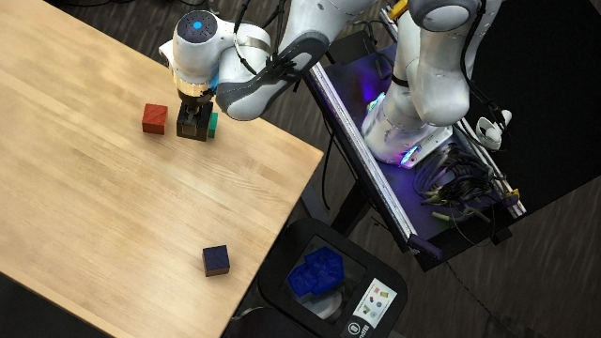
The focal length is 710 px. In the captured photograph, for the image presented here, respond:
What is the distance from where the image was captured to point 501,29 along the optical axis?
1922mm

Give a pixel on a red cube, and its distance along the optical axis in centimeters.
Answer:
[157,118], 159.8 centimeters

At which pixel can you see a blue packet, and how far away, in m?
(312, 275), 2.109 m

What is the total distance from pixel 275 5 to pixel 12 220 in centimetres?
180.6

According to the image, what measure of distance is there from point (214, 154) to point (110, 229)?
0.29m

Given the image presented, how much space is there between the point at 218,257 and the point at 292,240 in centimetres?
58.4

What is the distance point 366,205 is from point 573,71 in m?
0.68

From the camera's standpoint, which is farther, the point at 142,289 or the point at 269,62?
the point at 142,289

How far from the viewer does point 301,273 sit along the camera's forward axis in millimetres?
2102

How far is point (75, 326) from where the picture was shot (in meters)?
2.41

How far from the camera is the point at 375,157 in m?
1.69

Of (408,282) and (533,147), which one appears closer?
(533,147)

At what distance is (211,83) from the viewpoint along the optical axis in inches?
53.35

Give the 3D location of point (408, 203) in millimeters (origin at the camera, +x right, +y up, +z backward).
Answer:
(253, -80, -1668)

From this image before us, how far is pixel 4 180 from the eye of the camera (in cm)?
154.1

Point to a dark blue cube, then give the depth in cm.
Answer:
(221, 265), 149.0 cm

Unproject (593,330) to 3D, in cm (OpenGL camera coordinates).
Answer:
(109.5, -60.7, -267.5)

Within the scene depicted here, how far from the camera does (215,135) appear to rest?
5.449 feet

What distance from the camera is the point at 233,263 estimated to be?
154.8 centimetres

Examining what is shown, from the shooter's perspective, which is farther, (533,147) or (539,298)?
(539,298)
